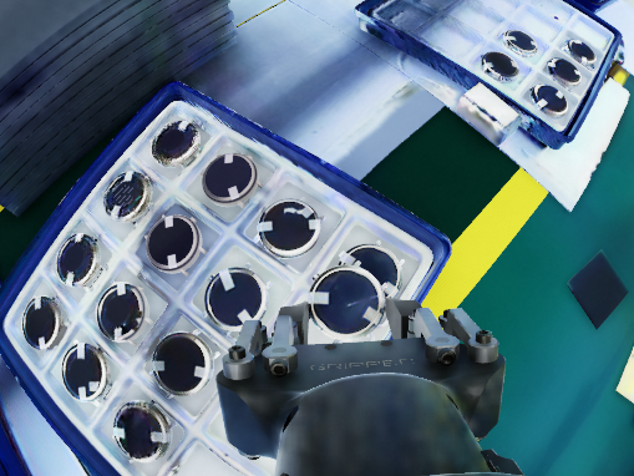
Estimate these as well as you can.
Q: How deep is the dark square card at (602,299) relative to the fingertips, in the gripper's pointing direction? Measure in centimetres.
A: 6.2
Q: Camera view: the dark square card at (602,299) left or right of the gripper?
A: right
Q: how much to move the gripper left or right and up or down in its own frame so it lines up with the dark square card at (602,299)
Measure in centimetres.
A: 24.3 right, 3.0 down
